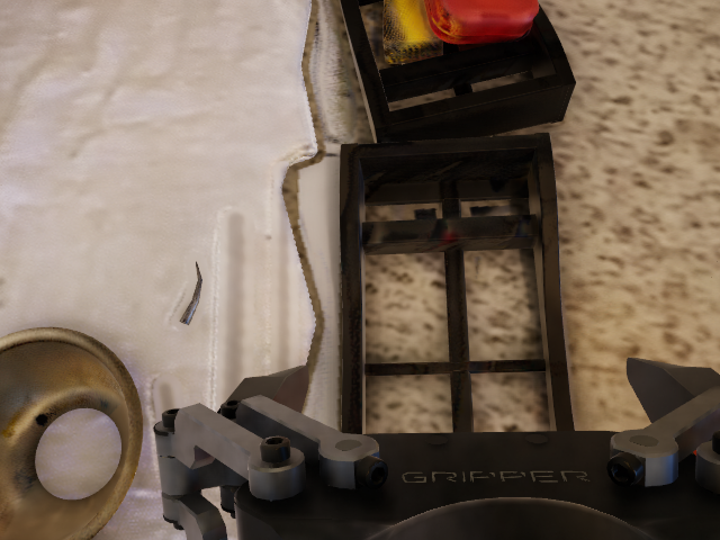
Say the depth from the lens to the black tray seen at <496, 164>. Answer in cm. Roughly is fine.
29 centimetres
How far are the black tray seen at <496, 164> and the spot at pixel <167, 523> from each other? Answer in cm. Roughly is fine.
19 centimetres
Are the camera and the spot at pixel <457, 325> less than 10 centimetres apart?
No
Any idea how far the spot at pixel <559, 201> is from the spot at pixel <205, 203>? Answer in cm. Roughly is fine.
16 centimetres
